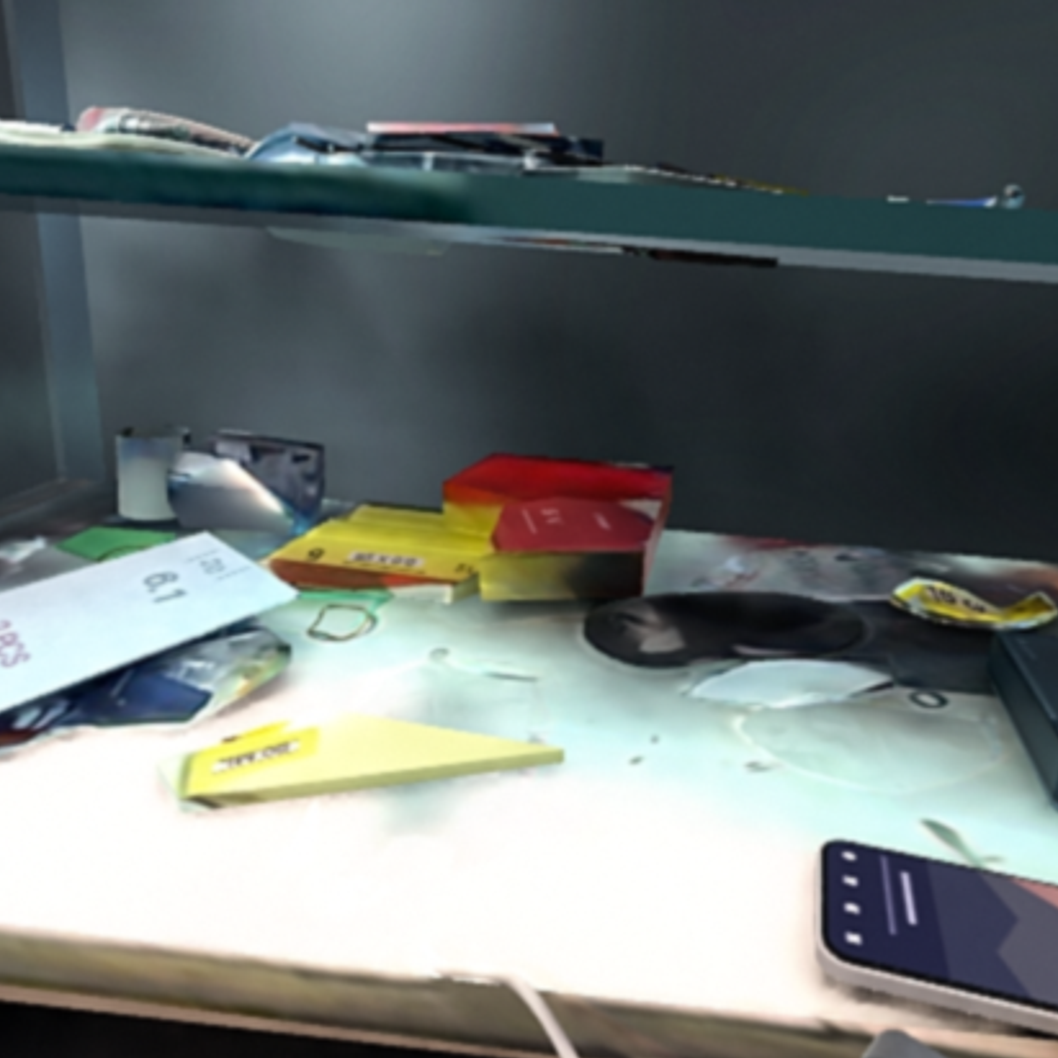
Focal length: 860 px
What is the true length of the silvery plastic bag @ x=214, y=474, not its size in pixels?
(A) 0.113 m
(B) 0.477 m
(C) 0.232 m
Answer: (A) 0.113 m
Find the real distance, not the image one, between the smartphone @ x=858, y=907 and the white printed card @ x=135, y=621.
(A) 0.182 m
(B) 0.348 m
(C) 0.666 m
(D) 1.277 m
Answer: (B) 0.348 m
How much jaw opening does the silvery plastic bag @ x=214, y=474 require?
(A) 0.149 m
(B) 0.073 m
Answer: (B) 0.073 m
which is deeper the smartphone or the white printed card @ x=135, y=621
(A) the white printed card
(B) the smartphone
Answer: (A) the white printed card
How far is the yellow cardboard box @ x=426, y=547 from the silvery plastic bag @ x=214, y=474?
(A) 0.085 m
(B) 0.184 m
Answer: (B) 0.184 m
